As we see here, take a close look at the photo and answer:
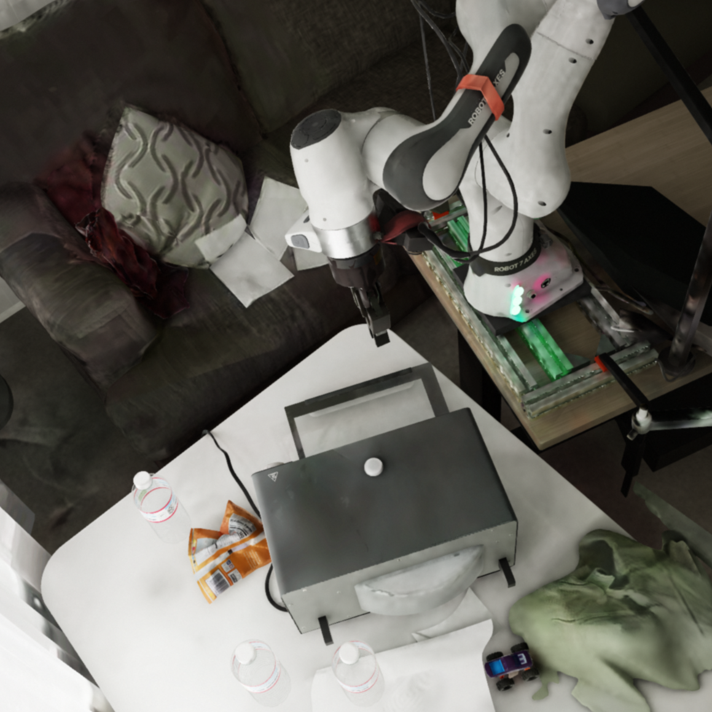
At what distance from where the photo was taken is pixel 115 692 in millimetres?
1429

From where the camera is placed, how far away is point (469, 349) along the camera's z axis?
72.76 inches

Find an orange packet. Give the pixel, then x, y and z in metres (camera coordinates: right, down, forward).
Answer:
(228, 556), at (-0.212, 0.333, 1.494)

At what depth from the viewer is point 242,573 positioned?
1.50m

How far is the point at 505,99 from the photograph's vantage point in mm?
1116

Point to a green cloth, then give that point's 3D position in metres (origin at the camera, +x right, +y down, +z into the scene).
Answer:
[635, 625], at (0.407, 0.393, 1.320)

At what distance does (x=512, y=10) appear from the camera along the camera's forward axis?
110.8 centimetres

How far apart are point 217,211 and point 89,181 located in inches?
13.32

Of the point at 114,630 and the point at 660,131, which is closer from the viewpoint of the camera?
the point at 114,630

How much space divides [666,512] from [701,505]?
2.753 feet

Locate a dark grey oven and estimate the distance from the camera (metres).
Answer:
(364, 546), 1.298 metres

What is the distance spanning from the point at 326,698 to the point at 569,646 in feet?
1.23

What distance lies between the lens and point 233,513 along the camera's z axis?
5.002 feet

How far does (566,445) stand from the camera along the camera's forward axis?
2399 mm

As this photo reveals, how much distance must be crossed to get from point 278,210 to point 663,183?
1.01 meters

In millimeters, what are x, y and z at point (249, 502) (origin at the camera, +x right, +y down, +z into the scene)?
(-188, 258, 1587)

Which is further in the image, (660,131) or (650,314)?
(660,131)

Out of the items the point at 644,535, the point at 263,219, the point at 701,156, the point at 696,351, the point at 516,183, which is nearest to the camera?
the point at 516,183

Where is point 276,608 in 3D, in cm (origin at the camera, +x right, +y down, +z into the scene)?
(-13.0, 41.1, 147.1)

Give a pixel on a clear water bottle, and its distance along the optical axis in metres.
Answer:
(266, 669), 1.264 metres

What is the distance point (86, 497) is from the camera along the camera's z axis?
2.48 m
